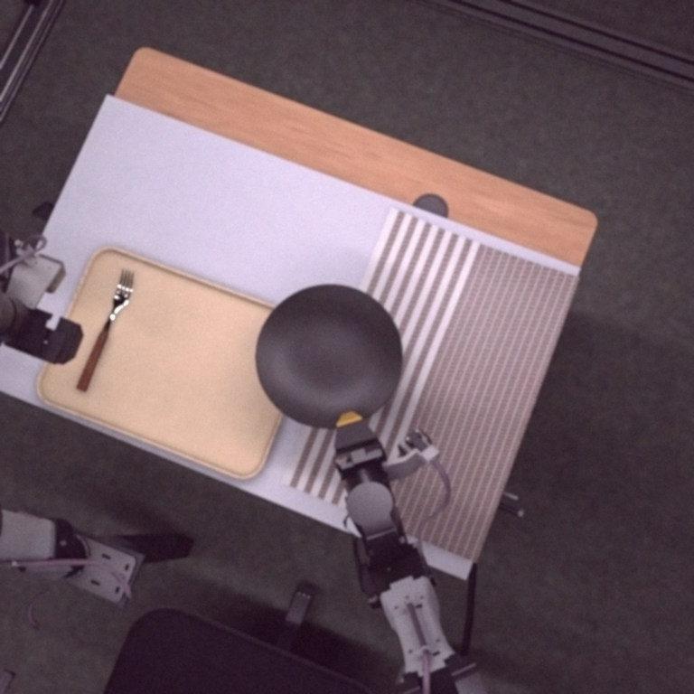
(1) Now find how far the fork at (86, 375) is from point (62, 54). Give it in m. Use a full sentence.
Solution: The fork at (86, 375) lies at a distance from point (62, 54) of about 1.22 meters.
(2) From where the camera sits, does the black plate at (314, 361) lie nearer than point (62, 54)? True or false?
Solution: True.
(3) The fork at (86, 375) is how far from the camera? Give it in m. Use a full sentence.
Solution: The depth of the fork at (86, 375) is 1.45 meters.
